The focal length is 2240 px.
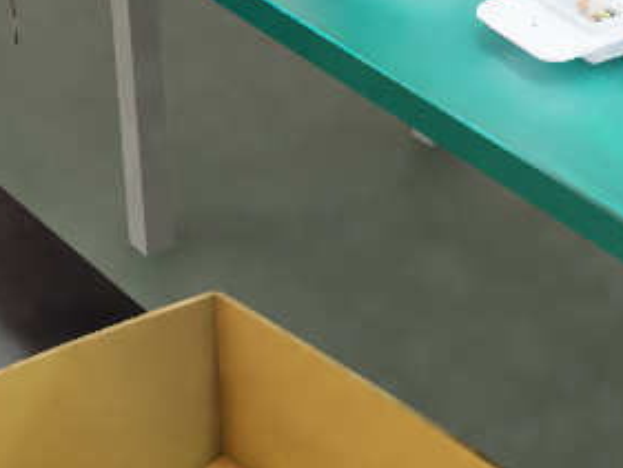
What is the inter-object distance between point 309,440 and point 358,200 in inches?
43.84

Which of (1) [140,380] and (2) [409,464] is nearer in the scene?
(2) [409,464]

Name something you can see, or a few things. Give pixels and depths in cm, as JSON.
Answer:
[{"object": "cardboard waste box", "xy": [207, 378], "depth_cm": 179.8}]

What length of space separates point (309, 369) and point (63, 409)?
0.191 m

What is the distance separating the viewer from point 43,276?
2239 mm

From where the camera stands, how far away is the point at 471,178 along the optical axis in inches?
112.91

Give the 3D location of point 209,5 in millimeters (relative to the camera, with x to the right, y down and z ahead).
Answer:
(-151, -338, 3309)

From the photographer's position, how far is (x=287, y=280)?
267.8cm

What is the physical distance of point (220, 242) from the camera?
2.753 meters

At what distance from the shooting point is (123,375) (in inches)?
68.55

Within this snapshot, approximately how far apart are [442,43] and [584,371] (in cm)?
97.6

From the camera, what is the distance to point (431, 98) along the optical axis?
1.529 metres

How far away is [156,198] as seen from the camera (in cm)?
269.9

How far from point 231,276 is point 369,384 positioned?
1.055 m

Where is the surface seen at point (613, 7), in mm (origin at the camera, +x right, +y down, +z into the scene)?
(218, -164, 1611)

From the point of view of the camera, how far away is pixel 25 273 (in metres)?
2.243
